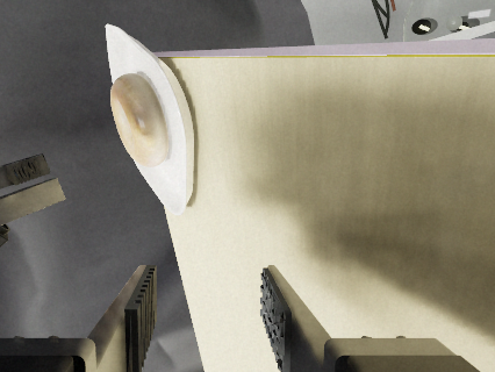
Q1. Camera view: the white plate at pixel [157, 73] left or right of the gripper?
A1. left

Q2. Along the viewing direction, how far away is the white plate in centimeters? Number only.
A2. 24.4

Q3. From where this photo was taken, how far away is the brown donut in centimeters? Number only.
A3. 24.7

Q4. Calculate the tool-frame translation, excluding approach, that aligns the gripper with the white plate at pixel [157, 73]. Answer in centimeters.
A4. 3.7 left / 11.8 up

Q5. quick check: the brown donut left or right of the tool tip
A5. left

